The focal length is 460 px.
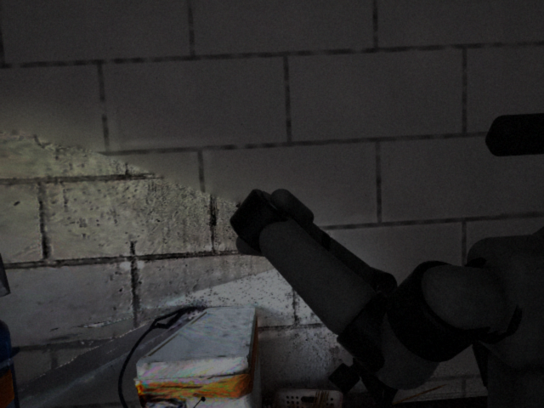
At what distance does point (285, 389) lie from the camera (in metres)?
1.067

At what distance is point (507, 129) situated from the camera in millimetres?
479

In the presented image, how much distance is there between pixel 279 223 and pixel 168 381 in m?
0.385

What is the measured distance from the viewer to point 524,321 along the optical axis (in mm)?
472

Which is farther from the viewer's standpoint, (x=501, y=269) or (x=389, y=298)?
(x=389, y=298)

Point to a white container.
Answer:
[218, 340]

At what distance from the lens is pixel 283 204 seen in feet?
2.173

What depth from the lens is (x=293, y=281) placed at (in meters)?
0.611

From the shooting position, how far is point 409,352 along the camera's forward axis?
20.19 inches

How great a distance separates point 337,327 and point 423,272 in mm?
140

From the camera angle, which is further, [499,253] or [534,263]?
[499,253]

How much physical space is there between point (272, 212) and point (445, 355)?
0.282m

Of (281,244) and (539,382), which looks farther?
(281,244)

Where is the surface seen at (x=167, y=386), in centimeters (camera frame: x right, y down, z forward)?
(-18.5, 32.4, 80.9)

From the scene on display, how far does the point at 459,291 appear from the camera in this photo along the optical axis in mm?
462

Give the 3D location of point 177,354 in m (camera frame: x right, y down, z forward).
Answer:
(-0.176, 0.278, 0.845)

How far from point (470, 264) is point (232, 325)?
1.863 ft

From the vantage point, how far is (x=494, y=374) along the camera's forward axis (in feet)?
1.754
